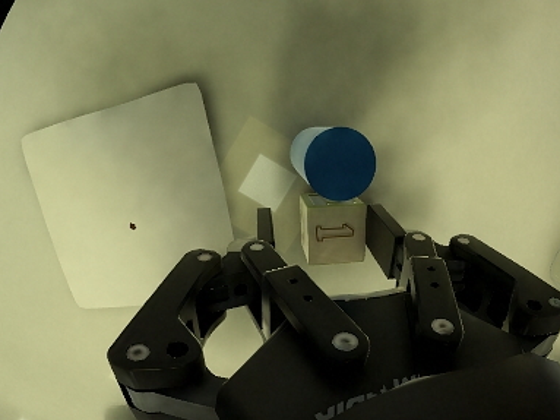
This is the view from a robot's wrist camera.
the blue cylinder located at 319,160 camera distance (mm)	126
the blue cylinder located at 319,160_width (mm)	28
deeper object, the flat white square located at 145,211 vs the wooden cube located at 320,233	flat white square
